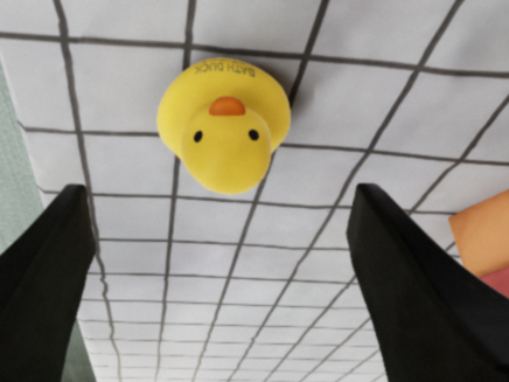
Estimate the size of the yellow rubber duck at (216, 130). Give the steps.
Physical size ≈ 4.1 cm
Edges: (192, 175), (252, 65)
Apparent size = sqrt((252 - 192)^2 + (175 - 65)^2) = 125 px
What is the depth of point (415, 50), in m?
0.165
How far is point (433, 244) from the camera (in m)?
0.112
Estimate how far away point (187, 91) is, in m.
0.160
